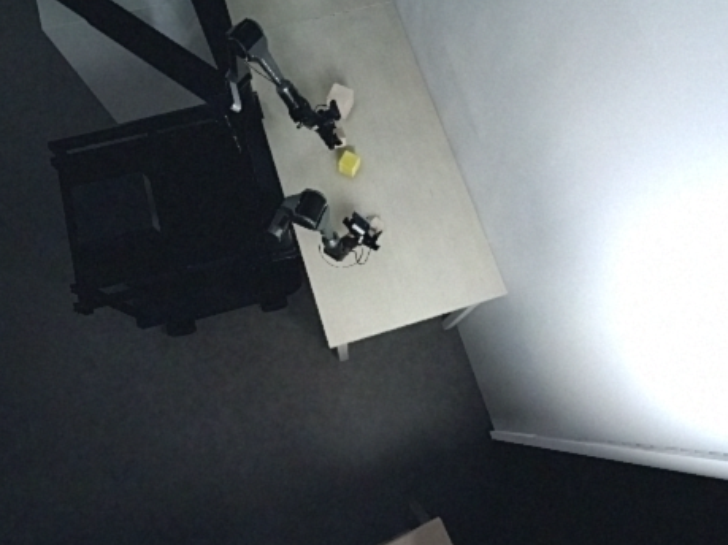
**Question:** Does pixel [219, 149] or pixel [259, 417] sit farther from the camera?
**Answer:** It would be pixel [259, 417].

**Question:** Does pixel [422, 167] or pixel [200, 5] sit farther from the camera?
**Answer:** It would be pixel [200, 5].

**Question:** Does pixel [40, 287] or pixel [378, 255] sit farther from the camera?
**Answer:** It would be pixel [40, 287].

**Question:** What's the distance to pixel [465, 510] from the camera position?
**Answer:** The depth is 2.0 m.

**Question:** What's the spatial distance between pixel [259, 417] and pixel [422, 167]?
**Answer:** approx 1.4 m

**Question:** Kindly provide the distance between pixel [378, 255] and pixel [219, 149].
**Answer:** They're about 0.8 m apart.

